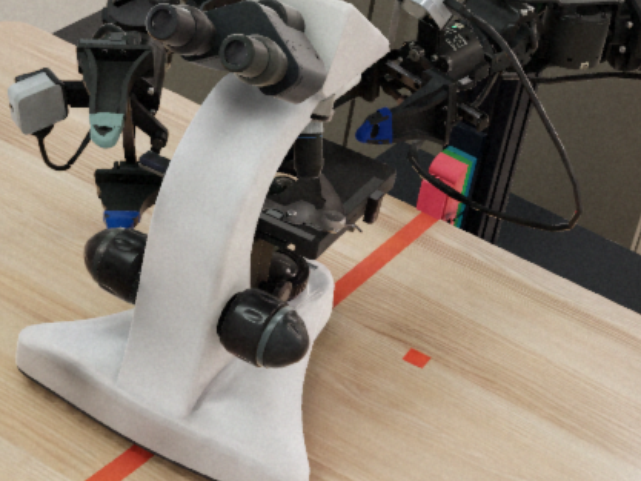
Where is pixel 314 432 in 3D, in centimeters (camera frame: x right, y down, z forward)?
(-0.5, 15.6, 143.6)

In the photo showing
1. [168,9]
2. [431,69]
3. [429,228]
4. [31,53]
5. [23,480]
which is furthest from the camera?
[31,53]

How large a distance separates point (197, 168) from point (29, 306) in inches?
11.70

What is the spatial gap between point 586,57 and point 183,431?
502 millimetres

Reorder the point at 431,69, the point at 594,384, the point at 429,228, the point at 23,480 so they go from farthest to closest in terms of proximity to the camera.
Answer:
the point at 429,228 → the point at 594,384 → the point at 431,69 → the point at 23,480

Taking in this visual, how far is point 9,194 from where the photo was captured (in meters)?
1.646

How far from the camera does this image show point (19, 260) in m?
1.563

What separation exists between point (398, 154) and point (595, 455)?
0.843 m

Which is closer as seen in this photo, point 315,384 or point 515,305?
point 315,384

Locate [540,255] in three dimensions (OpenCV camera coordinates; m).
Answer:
(0.262, 0.018, 2.112)

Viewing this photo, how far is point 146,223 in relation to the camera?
164.2 centimetres

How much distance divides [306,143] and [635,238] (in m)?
1.084

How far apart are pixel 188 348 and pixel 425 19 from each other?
1.112 feet

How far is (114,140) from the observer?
1380mm

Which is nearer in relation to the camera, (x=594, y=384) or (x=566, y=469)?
(x=566, y=469)

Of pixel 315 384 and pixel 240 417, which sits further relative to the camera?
pixel 315 384

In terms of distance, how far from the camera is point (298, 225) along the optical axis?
1354 mm

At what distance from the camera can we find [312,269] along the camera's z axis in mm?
1521

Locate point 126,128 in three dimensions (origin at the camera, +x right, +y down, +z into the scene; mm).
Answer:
(-164, -95, 1489)

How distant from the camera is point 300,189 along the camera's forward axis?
139.5 cm

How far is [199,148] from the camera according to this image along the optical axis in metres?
1.289

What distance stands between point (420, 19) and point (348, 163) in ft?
0.438

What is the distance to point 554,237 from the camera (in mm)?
2150
